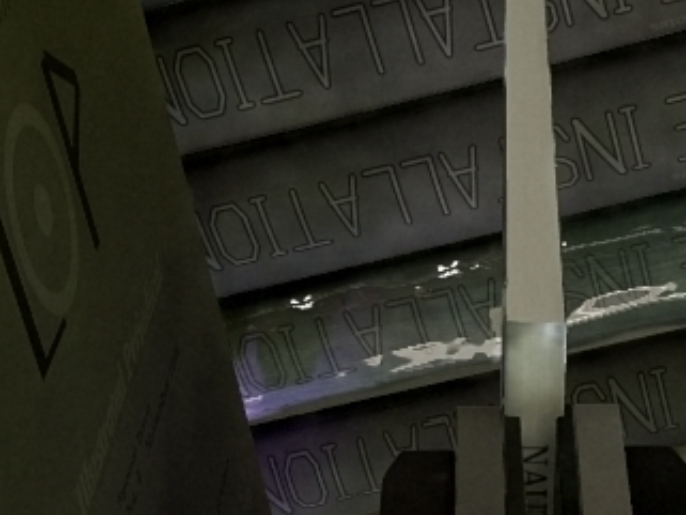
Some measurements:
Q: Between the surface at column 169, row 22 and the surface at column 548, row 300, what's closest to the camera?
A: The surface at column 548, row 300.
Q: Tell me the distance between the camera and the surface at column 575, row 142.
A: Around 41.9 centimetres.
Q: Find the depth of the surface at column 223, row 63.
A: Around 41.9 centimetres.
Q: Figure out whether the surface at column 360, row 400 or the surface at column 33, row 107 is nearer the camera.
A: The surface at column 33, row 107.
